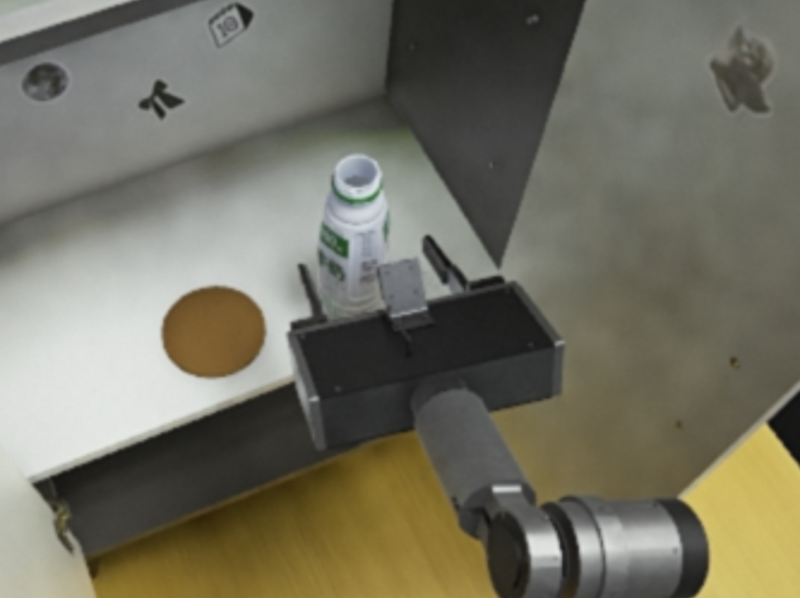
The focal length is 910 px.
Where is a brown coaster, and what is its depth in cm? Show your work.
Position in the image: (219, 342)
Edge pixels: (163, 344), (264, 319)
Size in the image = sqrt((264 - 163)^2 + (344 - 319)^2) = 104 px
Real size: about 9.5 cm
Distance = focal length * real size / size in the image = 910 * 9.5 / 104 = 83.1 cm
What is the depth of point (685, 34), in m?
0.486
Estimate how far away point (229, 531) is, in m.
1.087
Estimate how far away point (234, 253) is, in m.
0.883
